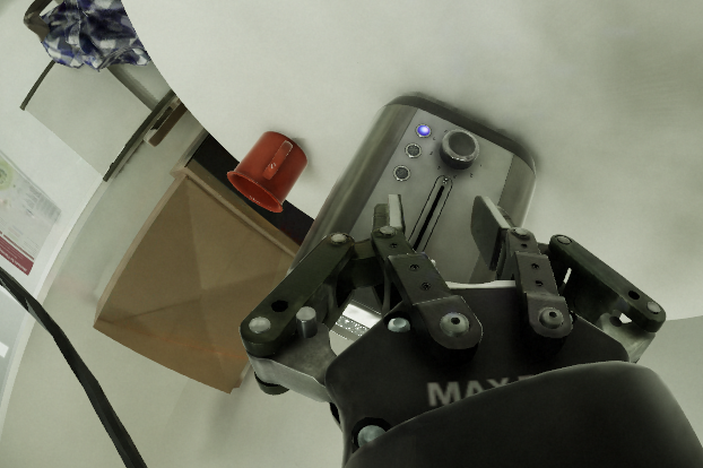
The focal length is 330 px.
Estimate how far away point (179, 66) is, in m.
0.381
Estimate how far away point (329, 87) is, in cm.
30.0
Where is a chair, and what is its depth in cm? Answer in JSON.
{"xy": [106, 127], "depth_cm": 85.3}
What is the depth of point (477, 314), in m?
0.086
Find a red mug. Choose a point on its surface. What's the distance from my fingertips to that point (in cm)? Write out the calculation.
Where the fingertips would meet: pixel (435, 210), depth ≈ 17.1 cm
Red mug: pixel (268, 176), depth ≈ 39.1 cm
Ahead = object depth - fingertip depth = 39.1 - 17.1 = 22.0 cm
Right of the fingertips ≈ -16.0 cm
Down from the fingertips ≈ -4.6 cm
Straight-line distance = sqrt(ahead^2 + right^2 + down^2) = sqrt(22.0^2 + (-16.0)^2 + (-4.6)^2) = 27.6 cm
